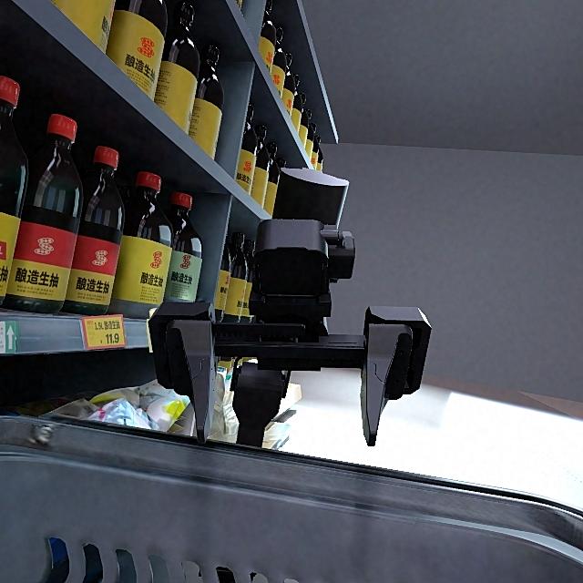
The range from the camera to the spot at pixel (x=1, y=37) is 505 mm.
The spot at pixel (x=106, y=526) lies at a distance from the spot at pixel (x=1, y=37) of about 567 mm.
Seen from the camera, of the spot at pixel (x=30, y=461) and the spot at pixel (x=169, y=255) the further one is the spot at pixel (x=169, y=255).
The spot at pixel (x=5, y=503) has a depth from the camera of 265 mm.
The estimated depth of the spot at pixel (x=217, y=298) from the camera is 1251 mm.
